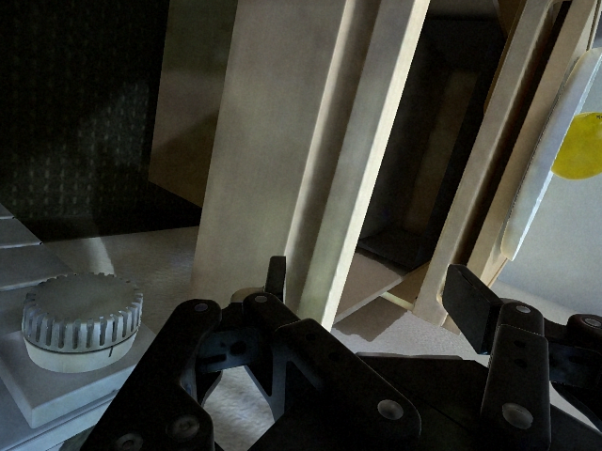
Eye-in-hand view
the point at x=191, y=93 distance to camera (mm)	638
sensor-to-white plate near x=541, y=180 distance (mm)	347
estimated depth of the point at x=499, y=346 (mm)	90
